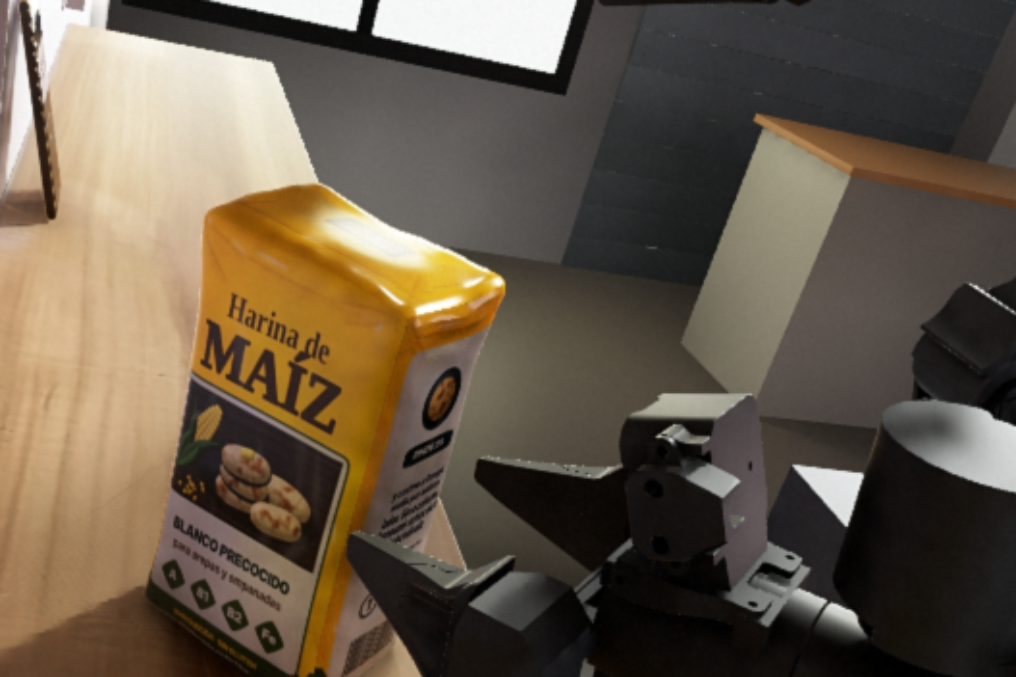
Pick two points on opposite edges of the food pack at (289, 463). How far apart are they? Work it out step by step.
Physical size ≈ 20.0 cm
Edges: (229, 661), (367, 212)
Size in the image = √((367 - 229)² + (661 - 212)²) = 470 px
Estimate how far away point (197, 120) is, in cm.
122.7
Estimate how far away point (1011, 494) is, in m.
0.289
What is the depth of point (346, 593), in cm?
44.1
